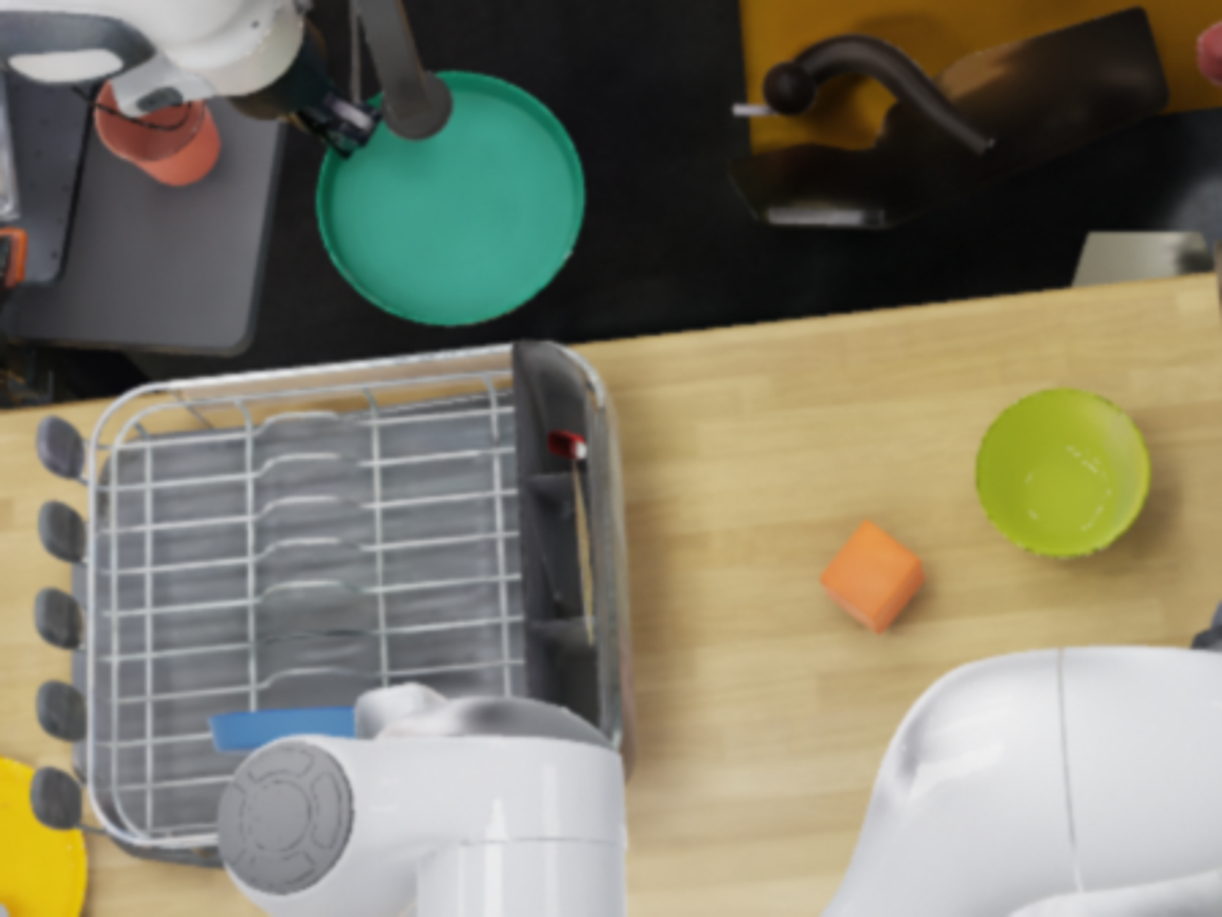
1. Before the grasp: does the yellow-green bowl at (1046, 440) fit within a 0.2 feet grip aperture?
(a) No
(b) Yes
(a)
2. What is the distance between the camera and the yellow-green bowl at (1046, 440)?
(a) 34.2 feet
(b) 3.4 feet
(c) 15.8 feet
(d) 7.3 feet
(d)
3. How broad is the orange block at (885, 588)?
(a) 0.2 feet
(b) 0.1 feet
(a)
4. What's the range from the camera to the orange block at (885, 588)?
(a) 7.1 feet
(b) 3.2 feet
(a)
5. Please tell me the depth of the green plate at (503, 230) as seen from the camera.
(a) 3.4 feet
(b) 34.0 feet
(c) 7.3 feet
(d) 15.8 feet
(c)
